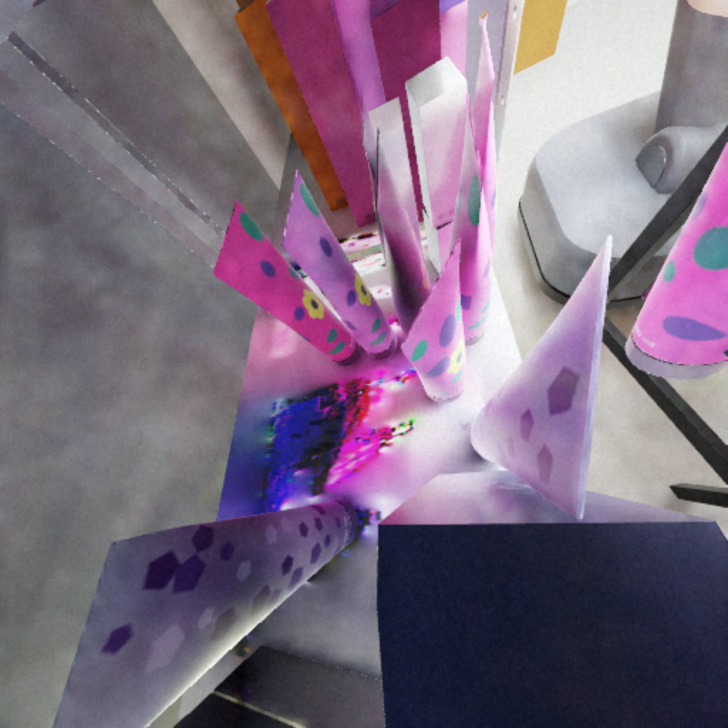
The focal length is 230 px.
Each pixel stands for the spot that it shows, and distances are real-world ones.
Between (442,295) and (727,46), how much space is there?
899 mm

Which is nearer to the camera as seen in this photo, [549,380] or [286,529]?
[549,380]

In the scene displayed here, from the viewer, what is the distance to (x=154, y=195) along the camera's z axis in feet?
1.025

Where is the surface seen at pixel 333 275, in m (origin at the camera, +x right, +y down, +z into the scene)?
(-0.025, -0.072, 0.186)

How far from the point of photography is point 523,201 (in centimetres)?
83.3

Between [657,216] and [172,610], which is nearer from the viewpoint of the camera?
[172,610]

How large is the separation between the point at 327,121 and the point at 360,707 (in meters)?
0.612

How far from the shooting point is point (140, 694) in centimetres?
9.5

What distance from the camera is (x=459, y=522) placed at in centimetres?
5.8

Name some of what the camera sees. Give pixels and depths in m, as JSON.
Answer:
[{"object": "purple tube", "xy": [242, 565], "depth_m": 0.138}, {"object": "pinkish-purple tube", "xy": [300, 238], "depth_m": 0.156}]

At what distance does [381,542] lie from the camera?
0.200 feet

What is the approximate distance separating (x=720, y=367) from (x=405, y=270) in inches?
8.41

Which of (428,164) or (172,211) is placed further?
(172,211)

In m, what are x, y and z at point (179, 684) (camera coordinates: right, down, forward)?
(-0.086, 0.149, 0.107)

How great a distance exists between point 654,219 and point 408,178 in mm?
462

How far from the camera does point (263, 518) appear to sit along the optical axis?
16.6 centimetres

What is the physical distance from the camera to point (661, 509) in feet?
0.176

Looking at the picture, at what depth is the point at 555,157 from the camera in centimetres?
70.0
